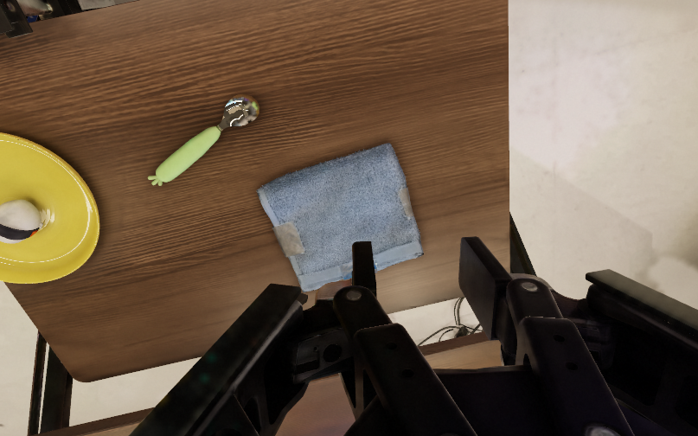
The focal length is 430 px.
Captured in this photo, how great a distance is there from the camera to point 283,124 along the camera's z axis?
0.470m

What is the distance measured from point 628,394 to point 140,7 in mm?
461

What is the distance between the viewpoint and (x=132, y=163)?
0.471 m

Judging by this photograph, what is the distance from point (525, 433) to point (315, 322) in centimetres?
5.9

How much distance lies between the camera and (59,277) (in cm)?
50.3

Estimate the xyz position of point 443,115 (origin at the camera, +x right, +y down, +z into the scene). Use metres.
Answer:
(0.107, -0.117, 0.487)

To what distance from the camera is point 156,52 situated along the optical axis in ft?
1.378

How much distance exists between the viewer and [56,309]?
0.550 m

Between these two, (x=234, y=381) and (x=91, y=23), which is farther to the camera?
(x=91, y=23)

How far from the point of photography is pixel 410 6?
0.427 meters

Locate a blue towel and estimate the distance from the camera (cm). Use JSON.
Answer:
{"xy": [336, 203], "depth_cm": 51.6}

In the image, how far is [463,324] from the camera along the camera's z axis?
163.6 cm

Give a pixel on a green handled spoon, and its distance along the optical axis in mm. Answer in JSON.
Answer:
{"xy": [187, 157], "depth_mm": 456}

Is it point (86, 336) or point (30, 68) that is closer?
point (30, 68)

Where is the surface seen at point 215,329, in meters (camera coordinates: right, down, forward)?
(-0.182, 0.151, 0.597)

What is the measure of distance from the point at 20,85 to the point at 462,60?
1.468 ft

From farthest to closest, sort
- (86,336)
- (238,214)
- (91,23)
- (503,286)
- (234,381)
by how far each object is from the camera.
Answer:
(86,336)
(238,214)
(91,23)
(503,286)
(234,381)

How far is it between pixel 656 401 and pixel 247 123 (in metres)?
0.419

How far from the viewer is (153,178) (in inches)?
18.51
